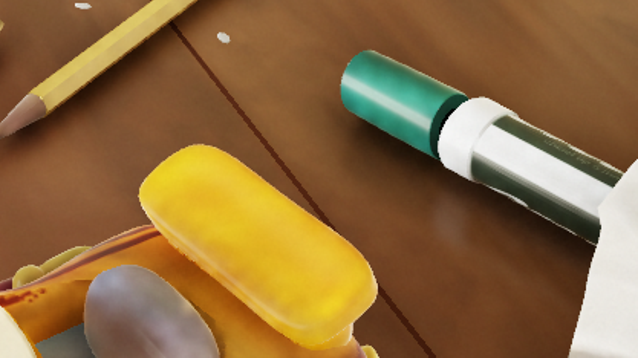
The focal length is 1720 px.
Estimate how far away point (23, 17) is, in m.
0.446
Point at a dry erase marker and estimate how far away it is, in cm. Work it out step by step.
Location: (481, 155)
Opposite edges: (513, 200), (547, 133)
Size in pixels = √((547 - 513)² + (200 - 133)²) = 75 px
Real size ≈ 1.6 cm
Distance = focal length · real size / size in pixels = 1720 · 1.6 / 75 = 36.7 cm
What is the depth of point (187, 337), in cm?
26.6
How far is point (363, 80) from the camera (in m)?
0.397
